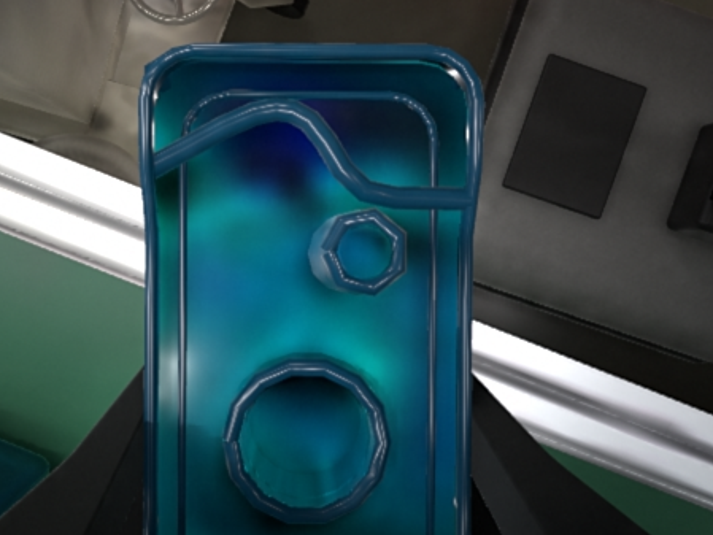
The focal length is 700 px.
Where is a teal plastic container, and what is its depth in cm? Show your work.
Pixel: (353, 321)
Opposite edges: (144, 346), (471, 347)
Span in pixels = sqrt((471 - 144)**2 + (347 - 346)**2) = 327 px
Physical span ~ 4.8 cm
Distance = focal length * physical span / span in pixels = 700 * 4.8 / 327 = 10.3 cm
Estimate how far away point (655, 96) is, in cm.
99.0
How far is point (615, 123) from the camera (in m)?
0.98
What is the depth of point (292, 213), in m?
0.11
